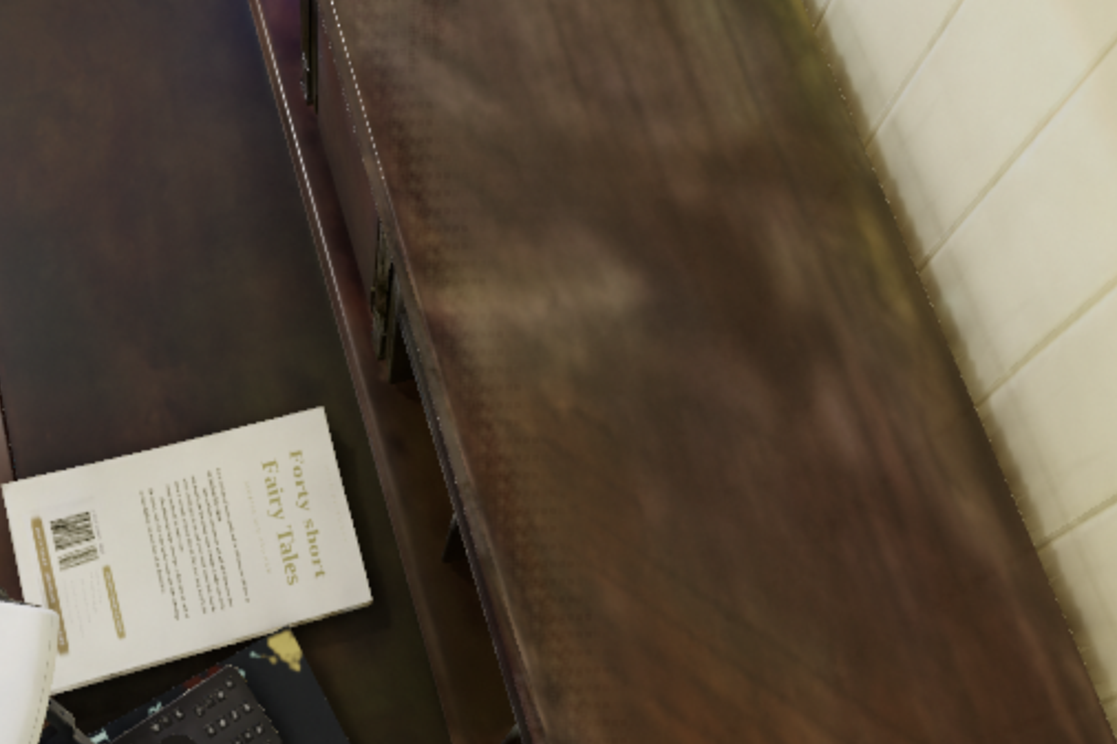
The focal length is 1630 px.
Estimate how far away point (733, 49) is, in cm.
92.6
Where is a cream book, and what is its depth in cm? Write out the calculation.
Location: (281, 513)
Endpoints: (22, 591), (348, 508)
Apparent span = sqrt((348 - 22)^2 + (591 - 508)^2) = 336 px
True span ≈ 19.9 cm
Distance = focal length * true span / apparent span = 1630 * 19.9 / 336 = 96.5 cm
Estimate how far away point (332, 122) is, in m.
1.07
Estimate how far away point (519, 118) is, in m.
0.89
